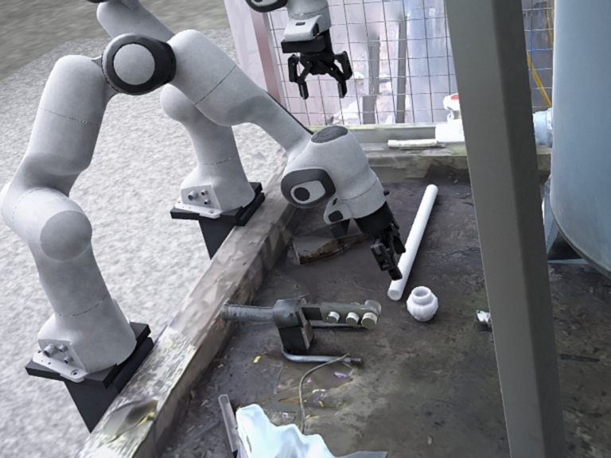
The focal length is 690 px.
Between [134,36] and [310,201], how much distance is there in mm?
442

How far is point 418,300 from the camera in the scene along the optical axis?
1481 mm

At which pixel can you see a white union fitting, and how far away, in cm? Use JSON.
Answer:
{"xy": [417, 302], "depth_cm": 148.6}

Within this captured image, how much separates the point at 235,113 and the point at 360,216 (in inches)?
12.34

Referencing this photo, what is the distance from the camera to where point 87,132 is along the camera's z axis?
1227mm

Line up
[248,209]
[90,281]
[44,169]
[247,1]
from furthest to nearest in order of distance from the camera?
[248,209] > [247,1] > [90,281] > [44,169]

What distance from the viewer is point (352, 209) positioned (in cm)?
135.6

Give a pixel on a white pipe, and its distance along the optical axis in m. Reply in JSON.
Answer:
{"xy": [414, 243], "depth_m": 1.718}

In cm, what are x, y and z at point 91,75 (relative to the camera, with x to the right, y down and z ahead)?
(-37.2, -26.6, 120.7)

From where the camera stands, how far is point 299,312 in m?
1.434

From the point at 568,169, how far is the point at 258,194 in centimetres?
91.6

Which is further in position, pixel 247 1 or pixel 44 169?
pixel 247 1

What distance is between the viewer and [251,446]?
115.7cm

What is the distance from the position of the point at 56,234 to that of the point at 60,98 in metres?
0.234

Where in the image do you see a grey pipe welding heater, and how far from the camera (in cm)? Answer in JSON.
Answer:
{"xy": [297, 314], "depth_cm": 143.5}

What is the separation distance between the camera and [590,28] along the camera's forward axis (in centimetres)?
105.3

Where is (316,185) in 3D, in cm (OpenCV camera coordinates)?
(2.0, -8.3, 132.4)

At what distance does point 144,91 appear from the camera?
118.7 centimetres

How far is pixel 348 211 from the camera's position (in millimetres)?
1363

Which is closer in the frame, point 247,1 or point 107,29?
point 247,1
